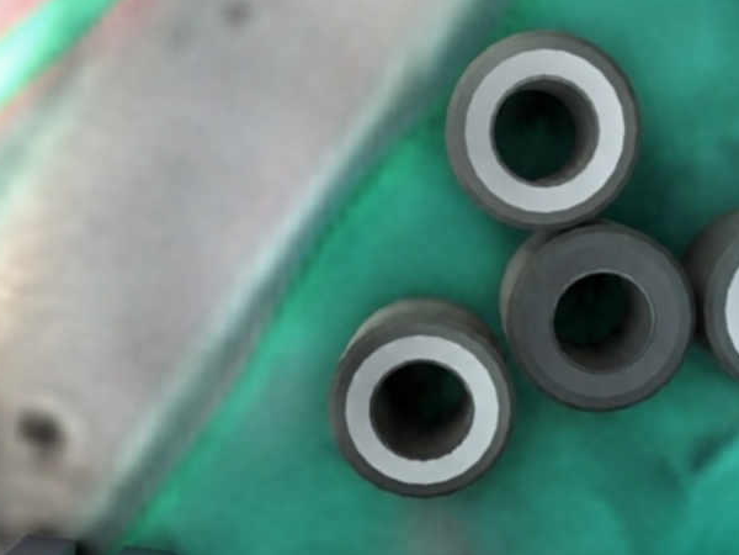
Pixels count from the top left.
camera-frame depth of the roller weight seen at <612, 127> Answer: 0.094m
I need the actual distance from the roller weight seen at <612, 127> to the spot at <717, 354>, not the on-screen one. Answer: 0.025m
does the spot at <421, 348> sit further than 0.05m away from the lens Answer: Yes
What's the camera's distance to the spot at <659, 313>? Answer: 0.096m
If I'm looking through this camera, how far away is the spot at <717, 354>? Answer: 0.097m
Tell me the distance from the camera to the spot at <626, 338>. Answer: 0.104m
